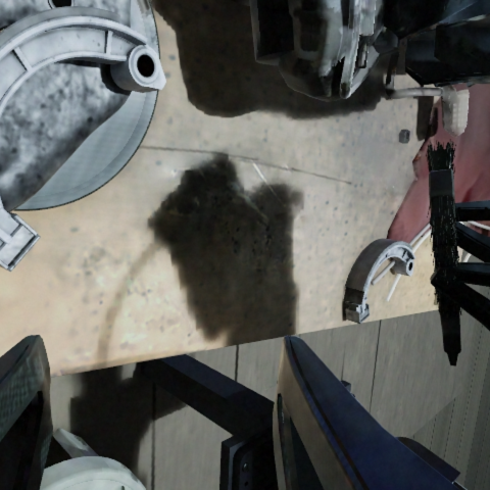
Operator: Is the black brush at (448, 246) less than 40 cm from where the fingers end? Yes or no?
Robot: Yes
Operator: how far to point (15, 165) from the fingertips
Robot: ~15.2 cm
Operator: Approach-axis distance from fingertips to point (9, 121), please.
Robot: ~13.7 cm
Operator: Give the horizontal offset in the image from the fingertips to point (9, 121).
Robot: 7.6 cm to the left
